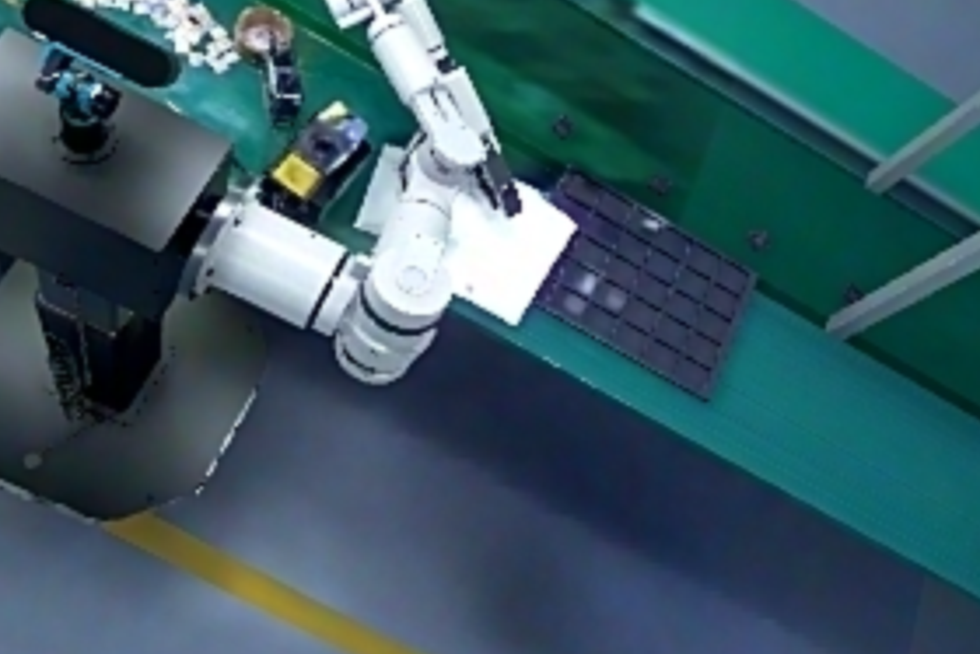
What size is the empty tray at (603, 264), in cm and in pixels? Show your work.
True span ≈ 37.4 cm
Opposite edges: (567, 243), (734, 337)
Apparent span = √((734 - 567)² + (337 - 243)²) = 192 px
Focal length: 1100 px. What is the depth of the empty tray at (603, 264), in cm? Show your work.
Distance from the camera = focal length · true span / apparent span = 1100 · 37.4 / 192 = 214.3 cm
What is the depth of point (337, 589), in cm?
238.5
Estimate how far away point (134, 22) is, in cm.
192.7
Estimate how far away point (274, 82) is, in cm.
186.7
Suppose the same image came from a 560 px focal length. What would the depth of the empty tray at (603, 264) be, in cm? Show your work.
Distance from the camera = focal length · true span / apparent span = 560 · 37.4 / 192 = 109.1 cm
